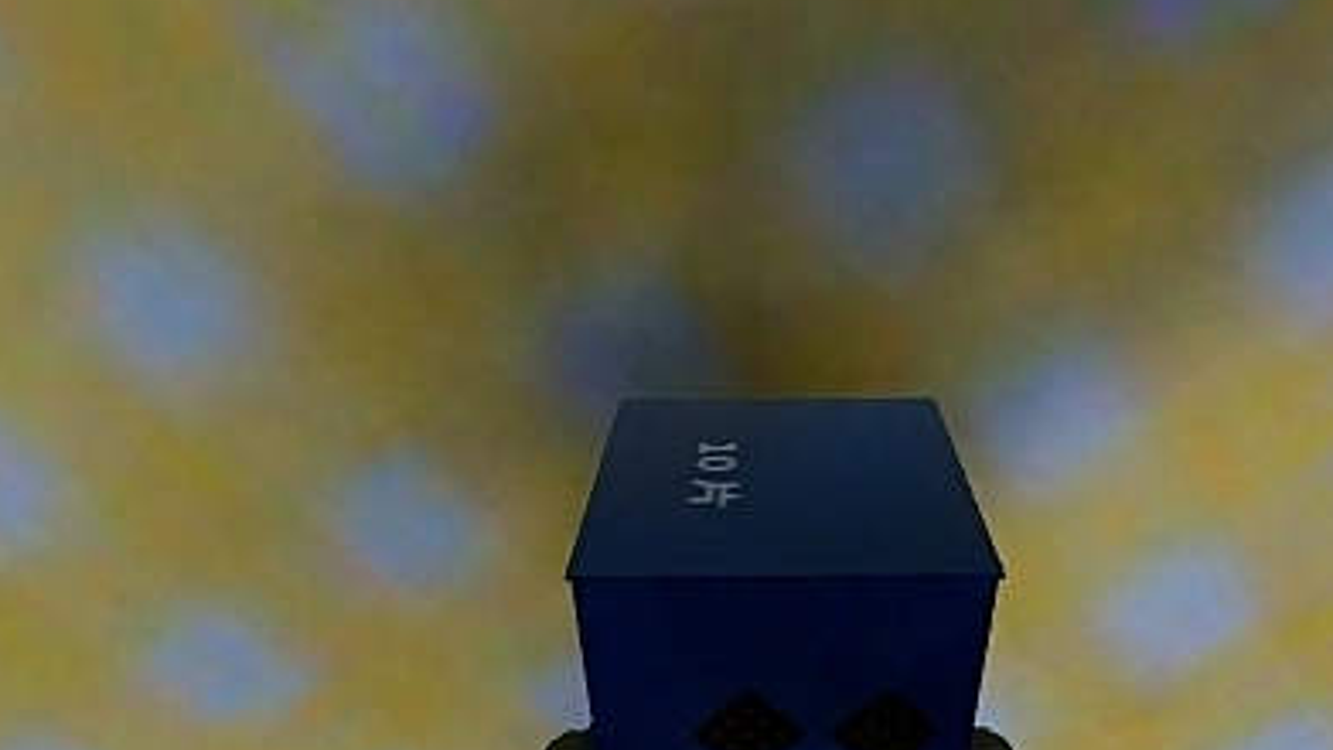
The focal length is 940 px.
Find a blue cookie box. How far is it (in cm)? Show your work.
Pixel: (761, 584)
Edge pixels: (587, 692), (981, 692)
Size in pixels = 981 − 587 = 394 px
True size ≈ 4.5 cm
Distance from the camera = focal length × true size / size in pixels = 940 × 4.5 / 394 = 10.7 cm
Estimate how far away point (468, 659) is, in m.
0.20
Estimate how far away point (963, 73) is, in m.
0.15
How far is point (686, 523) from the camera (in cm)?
10.7
